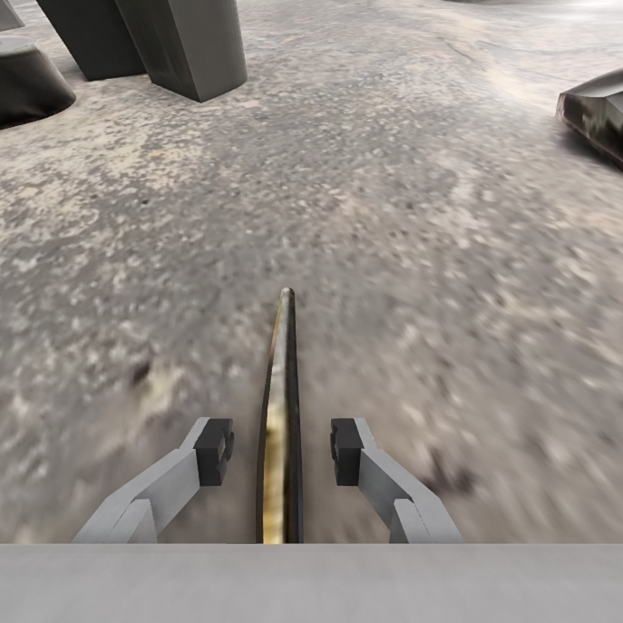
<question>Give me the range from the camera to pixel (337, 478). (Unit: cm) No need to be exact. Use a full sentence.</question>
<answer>Relative to the camera, pixel (337, 478) sits at a depth of 8 cm.</answer>
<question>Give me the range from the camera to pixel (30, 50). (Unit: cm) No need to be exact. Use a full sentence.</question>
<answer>Relative to the camera, pixel (30, 50) sits at a depth of 20 cm.</answer>
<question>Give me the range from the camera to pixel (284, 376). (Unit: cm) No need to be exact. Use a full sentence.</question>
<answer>Relative to the camera, pixel (284, 376) sits at a depth of 11 cm.</answer>
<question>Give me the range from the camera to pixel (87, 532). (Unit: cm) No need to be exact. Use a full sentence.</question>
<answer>Relative to the camera, pixel (87, 532) sits at a depth of 5 cm.</answer>
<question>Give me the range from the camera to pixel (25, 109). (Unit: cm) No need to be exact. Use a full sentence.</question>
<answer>Relative to the camera, pixel (25, 109) sits at a depth of 22 cm.</answer>
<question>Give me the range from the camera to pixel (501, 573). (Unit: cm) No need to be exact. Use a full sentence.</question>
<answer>Relative to the camera, pixel (501, 573) sits at a depth of 5 cm.</answer>
